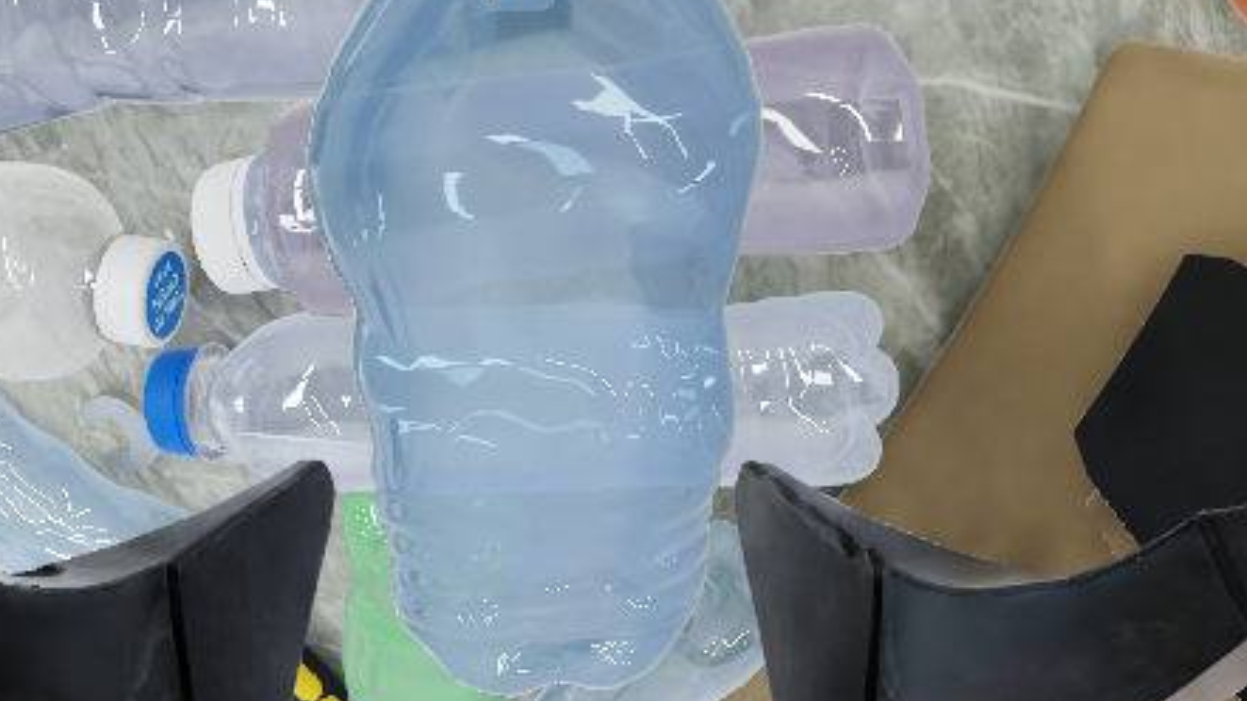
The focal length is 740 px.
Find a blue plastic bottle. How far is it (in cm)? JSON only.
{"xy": [482, 210], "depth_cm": 11.5}
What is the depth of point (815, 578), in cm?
10.7
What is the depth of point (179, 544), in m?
0.091
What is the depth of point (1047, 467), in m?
0.150
